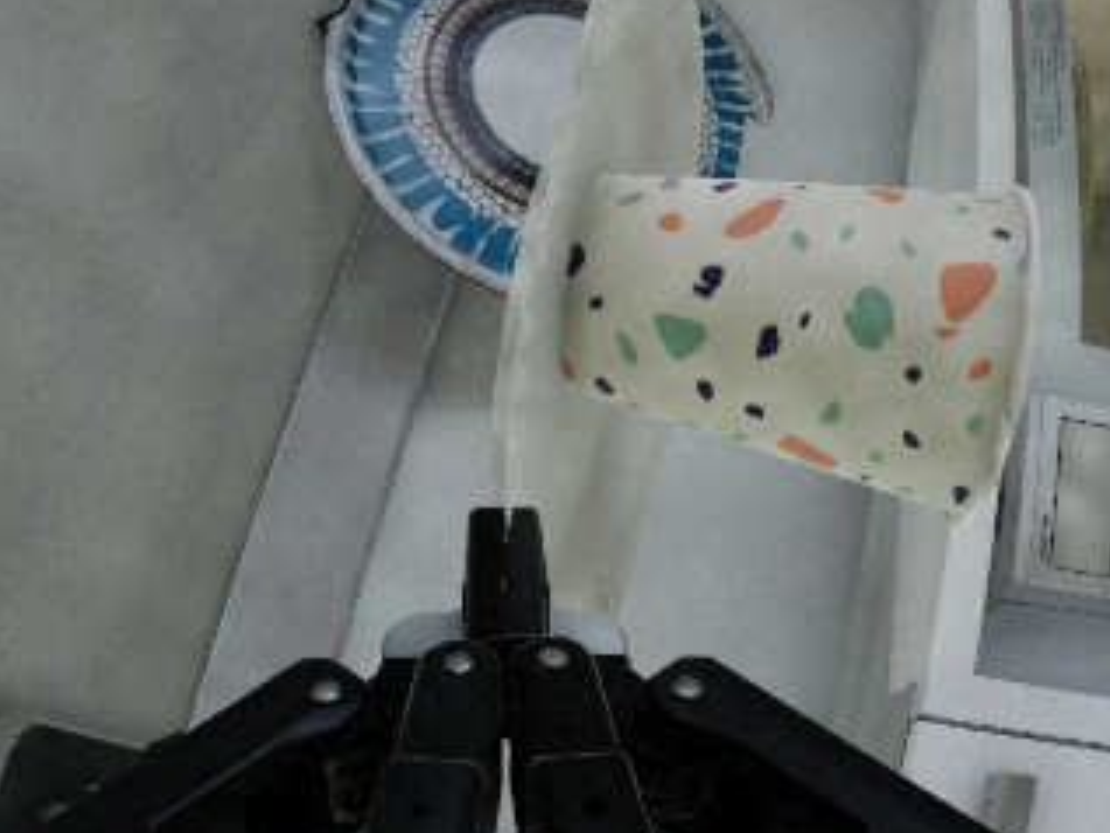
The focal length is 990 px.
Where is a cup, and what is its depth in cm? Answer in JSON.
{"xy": [908, 376], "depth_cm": 20.5}
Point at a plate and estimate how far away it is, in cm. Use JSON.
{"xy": [611, 449], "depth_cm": 32.6}
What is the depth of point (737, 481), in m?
0.774
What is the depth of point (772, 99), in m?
0.898
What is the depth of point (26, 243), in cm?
51.9
